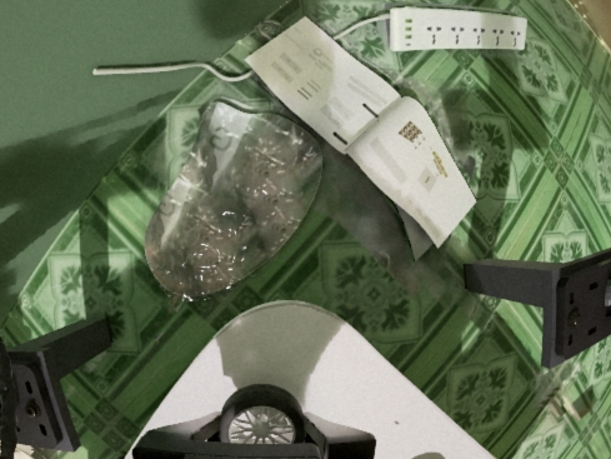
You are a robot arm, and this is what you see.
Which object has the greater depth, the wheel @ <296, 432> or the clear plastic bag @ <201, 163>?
the clear plastic bag
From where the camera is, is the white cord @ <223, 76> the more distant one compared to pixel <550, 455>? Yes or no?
no
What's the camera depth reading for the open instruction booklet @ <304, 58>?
about 46.3 cm
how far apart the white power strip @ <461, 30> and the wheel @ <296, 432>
about 63.0 cm
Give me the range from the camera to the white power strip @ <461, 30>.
about 48.2 cm
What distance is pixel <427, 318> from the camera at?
about 48.7 cm
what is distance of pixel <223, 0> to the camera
about 35.6 cm
